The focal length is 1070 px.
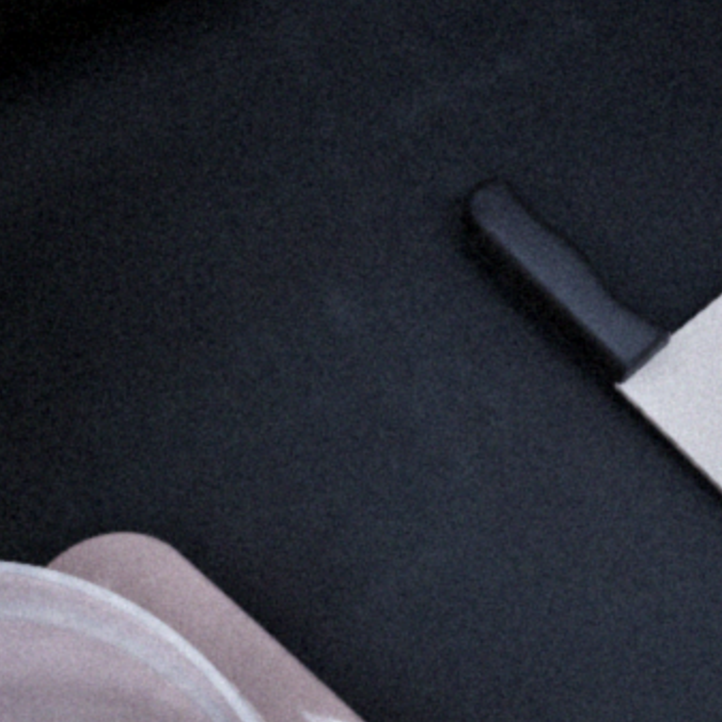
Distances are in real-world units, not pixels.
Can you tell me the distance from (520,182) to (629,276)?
3.5 cm

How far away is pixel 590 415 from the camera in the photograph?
8.47 inches

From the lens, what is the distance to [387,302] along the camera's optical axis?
236 mm

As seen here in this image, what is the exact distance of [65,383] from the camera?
239mm

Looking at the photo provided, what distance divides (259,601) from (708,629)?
8.1cm

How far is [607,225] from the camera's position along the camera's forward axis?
236 mm

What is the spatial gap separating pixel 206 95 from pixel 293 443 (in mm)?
105

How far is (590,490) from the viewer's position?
208 mm

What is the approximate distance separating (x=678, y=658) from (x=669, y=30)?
0.153 metres

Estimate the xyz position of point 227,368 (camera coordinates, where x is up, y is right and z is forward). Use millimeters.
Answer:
(-1, -29, 234)

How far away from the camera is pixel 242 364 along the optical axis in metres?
0.234

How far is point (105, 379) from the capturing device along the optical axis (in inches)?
9.36

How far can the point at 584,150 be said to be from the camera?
0.248m

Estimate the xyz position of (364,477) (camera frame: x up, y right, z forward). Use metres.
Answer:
(-0.023, 0.001, 0.217)

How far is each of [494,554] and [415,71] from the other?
128 mm

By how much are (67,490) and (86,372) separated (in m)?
0.028

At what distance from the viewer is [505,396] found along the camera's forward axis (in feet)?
0.722

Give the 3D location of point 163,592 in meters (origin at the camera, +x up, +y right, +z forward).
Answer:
(-0.041, -0.035, 0.196)
